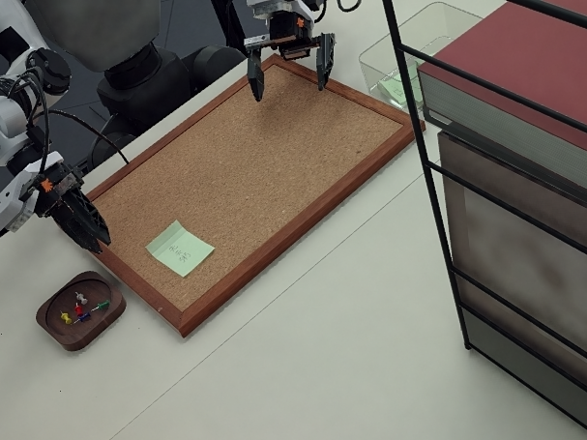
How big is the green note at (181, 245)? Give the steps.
True size: about 5.0 cm
Edge pixels: (163, 263), (192, 235)
Size in pixels = sqrt((192 - 163)^2 + (263 - 235)^2) = 40 px
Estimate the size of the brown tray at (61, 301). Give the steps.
True size: about 9.2 cm
Edge pixels: (50, 337), (111, 284)
Size in pixels = sqrt((111 - 50)^2 + (337 - 284)^2) = 81 px
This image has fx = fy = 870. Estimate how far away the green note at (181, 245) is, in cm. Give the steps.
Depth = focal length * true size / size in pixels = 870 * 5.0 / 40 = 108.8 cm
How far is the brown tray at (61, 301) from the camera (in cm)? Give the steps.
Depth = focal length * true size / size in pixels = 870 * 9.2 / 81 = 98.8 cm
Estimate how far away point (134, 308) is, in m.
1.02
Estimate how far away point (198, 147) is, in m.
1.17
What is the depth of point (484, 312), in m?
0.79
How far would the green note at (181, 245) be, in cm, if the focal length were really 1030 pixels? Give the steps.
Depth = focal length * true size / size in pixels = 1030 * 5.0 / 40 = 128.8 cm
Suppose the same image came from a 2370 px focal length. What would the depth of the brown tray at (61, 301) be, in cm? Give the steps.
Depth = focal length * true size / size in pixels = 2370 * 9.2 / 81 = 269.2 cm
